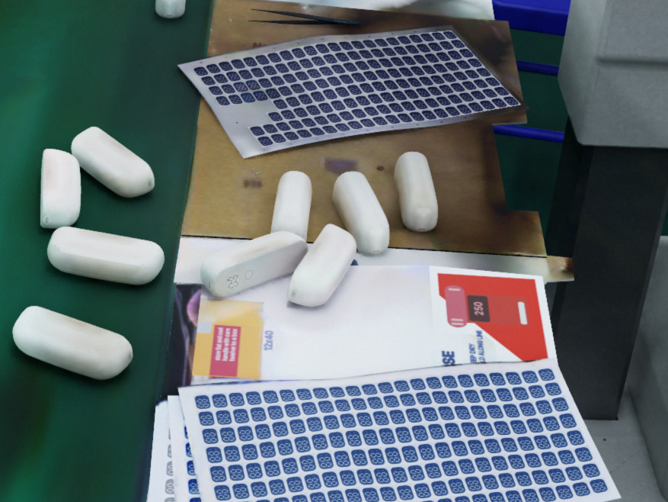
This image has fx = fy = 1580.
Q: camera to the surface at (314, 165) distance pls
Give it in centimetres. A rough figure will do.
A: 168 centimeters
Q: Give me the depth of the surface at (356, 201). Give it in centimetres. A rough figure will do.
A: 156 centimeters
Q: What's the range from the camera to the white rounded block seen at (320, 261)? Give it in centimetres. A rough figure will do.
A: 148 centimeters
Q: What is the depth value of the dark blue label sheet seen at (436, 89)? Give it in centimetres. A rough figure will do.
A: 182 centimeters
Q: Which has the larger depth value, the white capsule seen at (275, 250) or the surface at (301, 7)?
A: the surface at (301, 7)
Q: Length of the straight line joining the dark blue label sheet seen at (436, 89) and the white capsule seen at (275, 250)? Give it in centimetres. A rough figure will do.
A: 42 centimeters
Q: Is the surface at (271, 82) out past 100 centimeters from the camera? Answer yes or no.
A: yes
